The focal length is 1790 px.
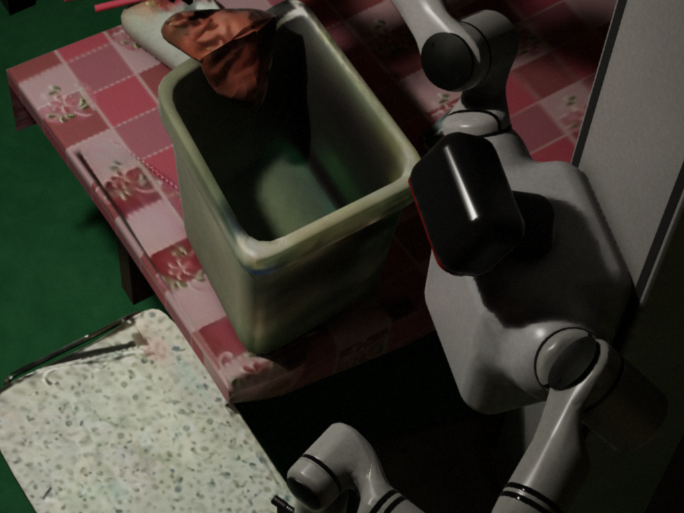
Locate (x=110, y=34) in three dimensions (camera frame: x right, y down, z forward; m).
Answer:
(-0.363, -0.348, 2.796)

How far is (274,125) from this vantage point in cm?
264.3

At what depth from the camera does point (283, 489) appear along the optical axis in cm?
243.0

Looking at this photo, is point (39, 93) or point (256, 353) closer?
point (256, 353)

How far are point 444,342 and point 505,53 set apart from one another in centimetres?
36.9

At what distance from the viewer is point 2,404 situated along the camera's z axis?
8.108 feet

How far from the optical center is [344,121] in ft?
8.181

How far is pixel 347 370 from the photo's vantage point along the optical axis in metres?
3.299

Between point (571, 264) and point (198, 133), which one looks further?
point (198, 133)

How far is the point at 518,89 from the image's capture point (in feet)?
9.155

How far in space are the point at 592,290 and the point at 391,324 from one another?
569mm

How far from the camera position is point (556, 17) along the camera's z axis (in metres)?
2.886

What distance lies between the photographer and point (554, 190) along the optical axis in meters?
2.084

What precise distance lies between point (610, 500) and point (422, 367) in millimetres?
779

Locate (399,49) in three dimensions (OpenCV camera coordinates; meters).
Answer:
(0.091, -0.327, 2.821)

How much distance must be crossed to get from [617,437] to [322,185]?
2.842 ft

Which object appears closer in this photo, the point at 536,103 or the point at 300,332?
the point at 300,332
